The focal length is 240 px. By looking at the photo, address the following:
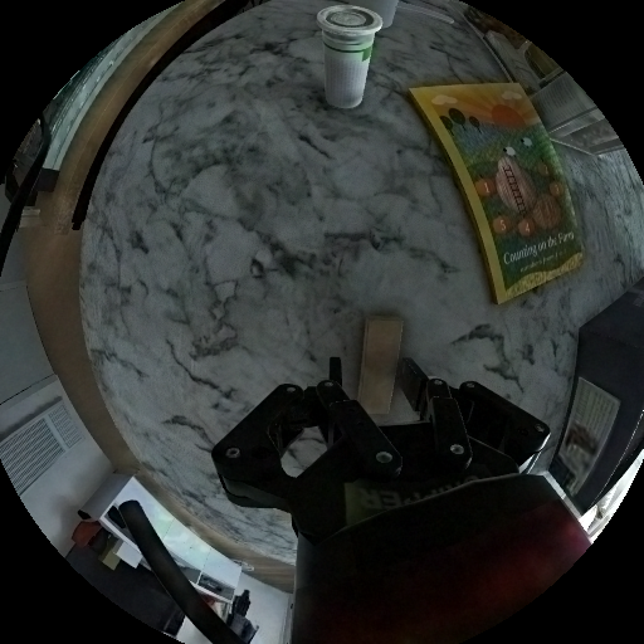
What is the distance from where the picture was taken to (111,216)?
15.9 cm

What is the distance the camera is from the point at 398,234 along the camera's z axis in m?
0.16

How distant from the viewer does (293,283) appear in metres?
0.17

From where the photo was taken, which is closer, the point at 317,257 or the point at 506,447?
the point at 506,447

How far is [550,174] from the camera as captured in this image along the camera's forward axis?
116 millimetres

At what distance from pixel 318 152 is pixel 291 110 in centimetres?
4.9

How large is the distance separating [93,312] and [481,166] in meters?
0.40

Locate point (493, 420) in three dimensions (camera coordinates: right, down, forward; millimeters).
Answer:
(83, 47, 89)

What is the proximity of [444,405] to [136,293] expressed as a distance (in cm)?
24.8

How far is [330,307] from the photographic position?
6.79 inches

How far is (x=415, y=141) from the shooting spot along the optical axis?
139 mm

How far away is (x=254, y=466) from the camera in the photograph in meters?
0.06

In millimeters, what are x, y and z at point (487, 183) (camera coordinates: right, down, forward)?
(128, -108, 134)

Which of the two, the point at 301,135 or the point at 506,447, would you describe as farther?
the point at 301,135

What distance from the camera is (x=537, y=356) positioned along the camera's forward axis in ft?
0.57

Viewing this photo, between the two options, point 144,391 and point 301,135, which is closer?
point 301,135

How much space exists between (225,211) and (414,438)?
0.18 metres
